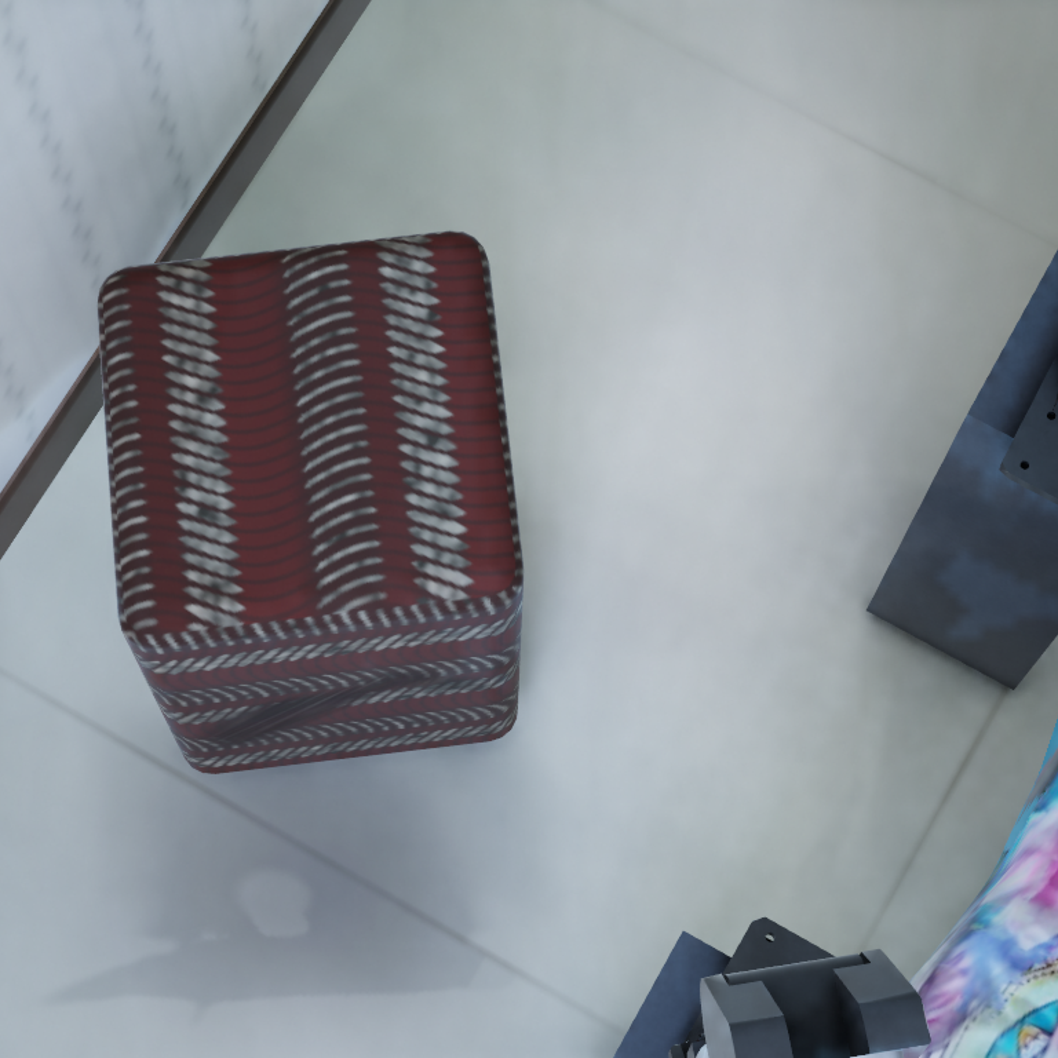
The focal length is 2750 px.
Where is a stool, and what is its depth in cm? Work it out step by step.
Location: (266, 503)
Opposite edges: (111, 526), (513, 482)
Span in pixels = √((513 - 111)² + (526 - 482)²) = 404 px
Physical span ≈ 27.3 cm
Distance = focal length · physical span / span in pixels = 2750 · 27.3 / 404 = 185.8 cm
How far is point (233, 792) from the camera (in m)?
2.28
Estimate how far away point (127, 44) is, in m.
2.02
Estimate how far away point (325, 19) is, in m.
2.40
